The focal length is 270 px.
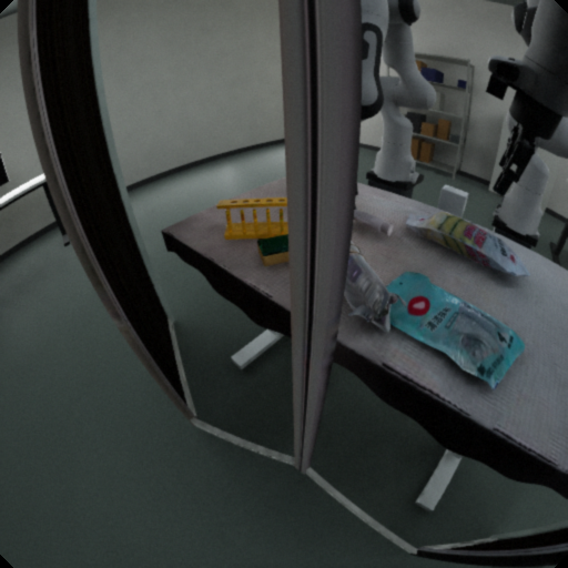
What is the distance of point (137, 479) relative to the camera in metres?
0.707

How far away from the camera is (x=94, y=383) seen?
3.336ft

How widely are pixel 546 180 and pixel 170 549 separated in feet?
5.411

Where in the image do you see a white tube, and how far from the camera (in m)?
(364, 220), 0.599 m

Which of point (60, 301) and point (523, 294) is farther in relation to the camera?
point (60, 301)

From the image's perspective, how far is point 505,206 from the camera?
0.638m

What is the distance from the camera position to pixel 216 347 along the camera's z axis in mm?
1199

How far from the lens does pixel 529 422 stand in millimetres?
237

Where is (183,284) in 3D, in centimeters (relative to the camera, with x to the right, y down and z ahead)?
(-60.8, 0.3, 155.9)

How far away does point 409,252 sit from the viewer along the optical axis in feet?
1.836

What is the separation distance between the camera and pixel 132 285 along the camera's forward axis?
0.729 metres

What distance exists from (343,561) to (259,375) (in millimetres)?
805

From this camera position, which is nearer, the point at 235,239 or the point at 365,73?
the point at 365,73

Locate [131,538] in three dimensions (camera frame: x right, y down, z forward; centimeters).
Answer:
(-52.6, 87.8, 52.2)

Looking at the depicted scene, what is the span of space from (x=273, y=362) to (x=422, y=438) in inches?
27.44

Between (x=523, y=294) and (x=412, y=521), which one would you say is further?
(x=412, y=521)

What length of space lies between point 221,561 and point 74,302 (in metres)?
1.732

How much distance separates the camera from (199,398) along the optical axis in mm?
996

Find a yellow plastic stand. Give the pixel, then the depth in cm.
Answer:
(252, 229), 63.1 cm
